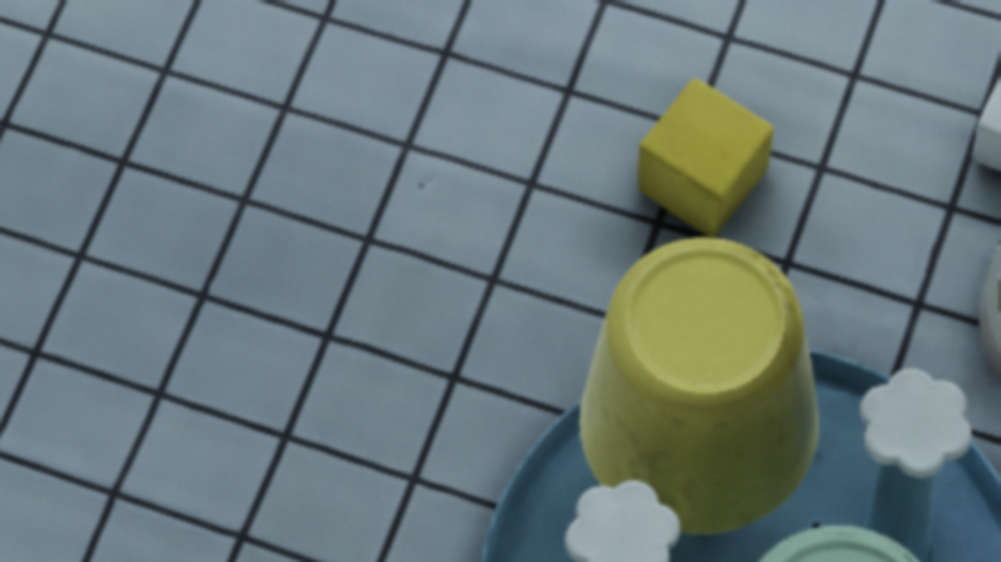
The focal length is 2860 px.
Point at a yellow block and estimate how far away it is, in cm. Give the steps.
Position in the image: (726, 151)
Endpoints: (668, 209), (738, 104)
Size in pixels = sqrt((738 - 668)^2 + (209 - 104)^2) = 126 px
Real size ≈ 4.5 cm
Distance = focal length * real size / size in pixels = 2860 * 4.5 / 126 = 102.1 cm
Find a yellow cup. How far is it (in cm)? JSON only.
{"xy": [731, 331], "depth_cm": 83.6}
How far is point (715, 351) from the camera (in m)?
0.834
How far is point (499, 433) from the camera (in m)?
0.974
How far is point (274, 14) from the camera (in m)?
1.044
